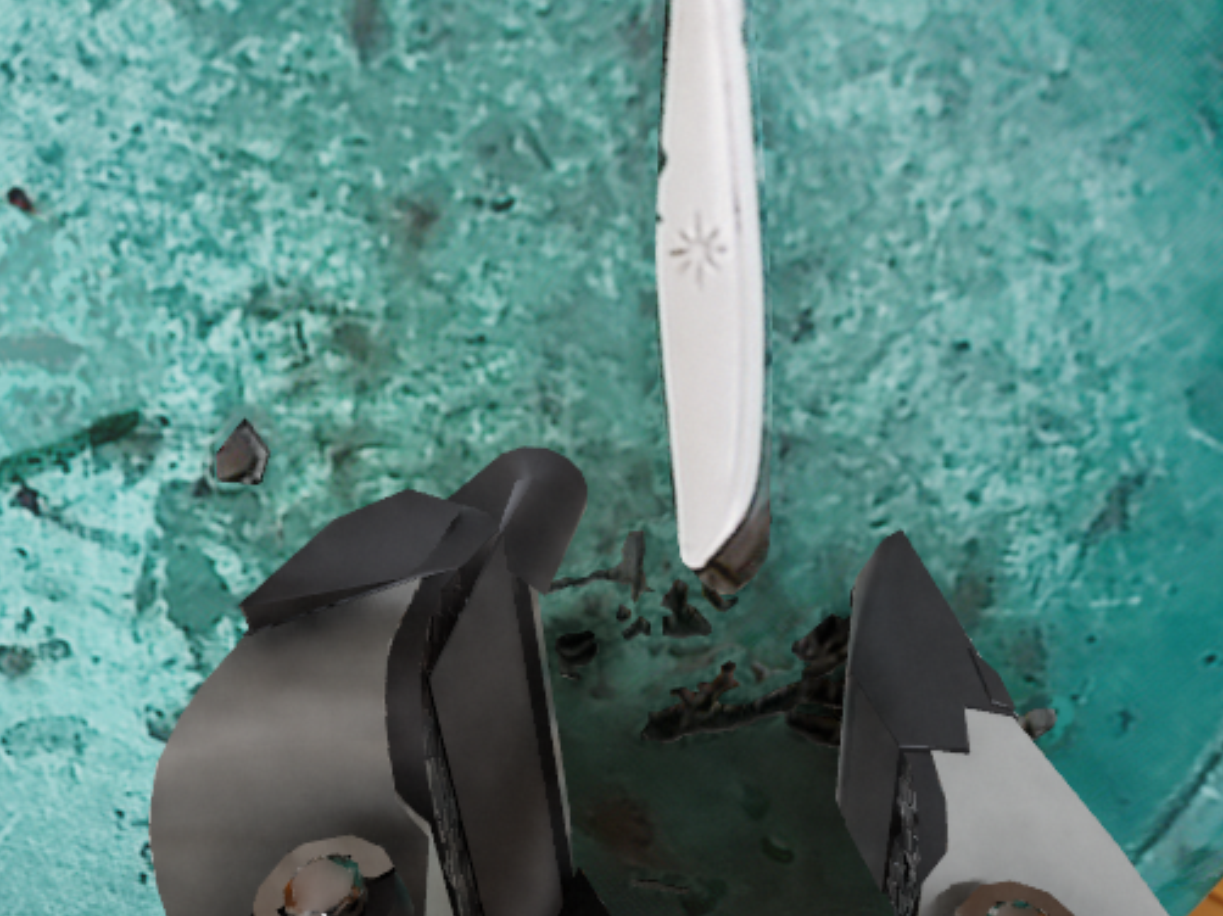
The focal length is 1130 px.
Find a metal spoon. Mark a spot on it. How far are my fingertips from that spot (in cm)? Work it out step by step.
Where the fingertips would meet: pixel (715, 597), depth ≈ 13.0 cm
Metal spoon: pixel (705, 135), depth ≈ 14.6 cm
Ahead = object depth − fingertip depth = 14.6 − 13.0 = 1.6 cm
Right of the fingertips ≈ -0.1 cm
Down from the fingertips ≈ -5.7 cm
Straight-line distance = √(ahead² + right² + down²) = √(1.6² + (-0.1)² + (-5.7)²) = 5.9 cm
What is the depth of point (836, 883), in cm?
18.1
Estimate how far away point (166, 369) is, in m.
0.16
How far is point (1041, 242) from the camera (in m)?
0.15
